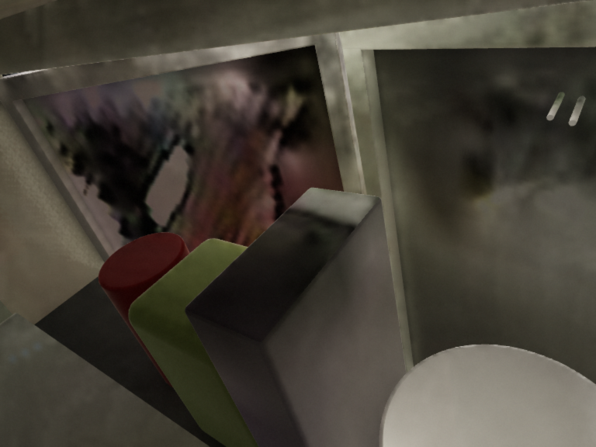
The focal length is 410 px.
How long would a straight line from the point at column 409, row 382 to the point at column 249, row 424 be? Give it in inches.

3.9 inches

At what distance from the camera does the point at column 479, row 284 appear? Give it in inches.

14.3 inches

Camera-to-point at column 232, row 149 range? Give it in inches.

18.4 inches

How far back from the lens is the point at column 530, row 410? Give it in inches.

10.3 inches

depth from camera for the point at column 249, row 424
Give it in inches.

9.4 inches

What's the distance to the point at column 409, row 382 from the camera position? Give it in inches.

9.8 inches

